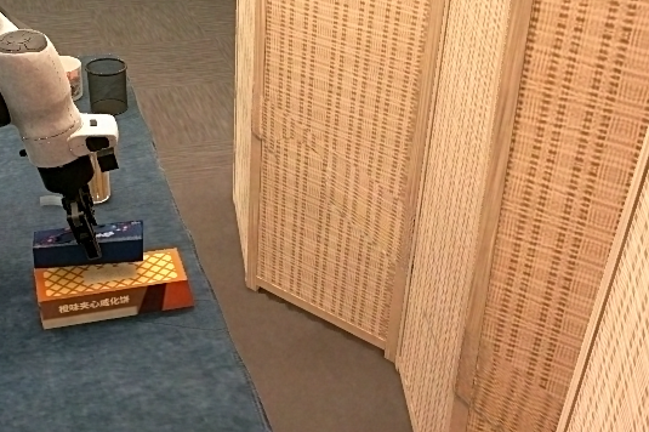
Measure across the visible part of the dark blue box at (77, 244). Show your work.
Physical size: about 16.2 cm
Edges: (32, 248), (142, 240)
Apparent size = sqrt((142 - 32)^2 + (248 - 240)^2) = 110 px
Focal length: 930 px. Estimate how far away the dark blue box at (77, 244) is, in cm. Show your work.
Distance = focal length * physical size / apparent size = 930 * 16.2 / 110 = 137.0 cm
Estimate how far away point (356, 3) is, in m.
2.058
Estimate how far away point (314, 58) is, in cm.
219.8
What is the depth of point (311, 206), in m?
2.423
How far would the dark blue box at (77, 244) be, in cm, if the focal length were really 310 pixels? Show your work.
Distance = focal length * physical size / apparent size = 310 * 16.2 / 110 = 45.7 cm
